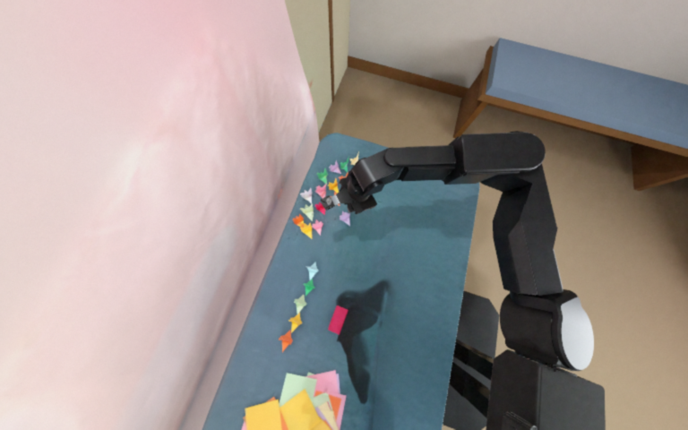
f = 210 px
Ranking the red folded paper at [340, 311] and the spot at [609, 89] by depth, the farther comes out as the spot at [609, 89].
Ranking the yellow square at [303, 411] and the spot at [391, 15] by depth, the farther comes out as the spot at [391, 15].
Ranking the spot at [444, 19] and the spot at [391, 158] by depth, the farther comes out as the spot at [444, 19].
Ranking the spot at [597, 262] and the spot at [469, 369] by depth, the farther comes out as the spot at [597, 262].
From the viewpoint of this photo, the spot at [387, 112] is 1.74 m away.
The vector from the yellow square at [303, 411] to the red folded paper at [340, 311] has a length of 0.26 m.
